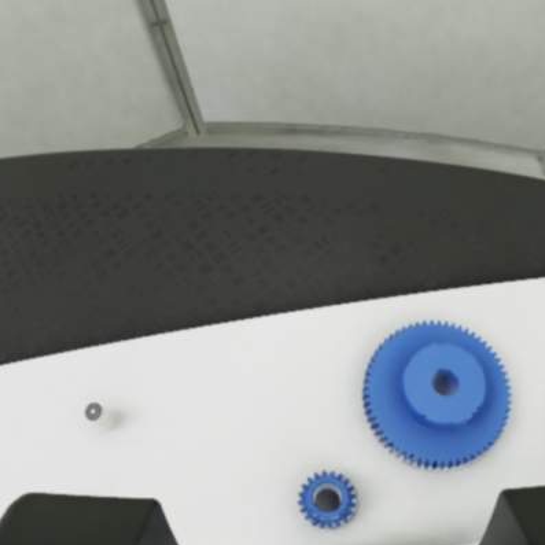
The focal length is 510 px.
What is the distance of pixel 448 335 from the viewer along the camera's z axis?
202mm

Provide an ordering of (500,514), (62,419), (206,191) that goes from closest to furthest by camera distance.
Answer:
1. (500,514)
2. (62,419)
3. (206,191)

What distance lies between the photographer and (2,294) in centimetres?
25.8

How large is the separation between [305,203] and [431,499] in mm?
157

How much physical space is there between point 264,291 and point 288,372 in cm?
4.5

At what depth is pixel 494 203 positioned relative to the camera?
0.254 metres

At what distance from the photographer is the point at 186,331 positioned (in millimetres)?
226

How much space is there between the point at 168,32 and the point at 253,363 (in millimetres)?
1033

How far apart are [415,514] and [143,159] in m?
0.238

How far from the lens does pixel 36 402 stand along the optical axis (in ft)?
0.710

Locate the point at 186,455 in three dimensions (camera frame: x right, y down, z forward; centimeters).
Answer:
(-3.7, 7.4, 19.7)

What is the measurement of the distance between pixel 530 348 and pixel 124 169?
9.39 inches

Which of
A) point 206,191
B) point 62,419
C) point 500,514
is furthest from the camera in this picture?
point 206,191

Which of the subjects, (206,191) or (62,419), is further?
(206,191)

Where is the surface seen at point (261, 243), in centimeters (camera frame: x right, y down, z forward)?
(-0.5, -1.4, 25.3)

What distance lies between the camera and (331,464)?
0.622ft

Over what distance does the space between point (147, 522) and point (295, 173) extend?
24.1 cm

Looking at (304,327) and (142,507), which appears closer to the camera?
(142,507)

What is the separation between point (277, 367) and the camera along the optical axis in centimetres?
21.3

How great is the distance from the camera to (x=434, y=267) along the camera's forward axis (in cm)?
23.7

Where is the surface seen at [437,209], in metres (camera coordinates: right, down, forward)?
(0.085, -0.035, 0.255)

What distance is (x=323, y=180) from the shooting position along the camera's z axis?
0.885 ft
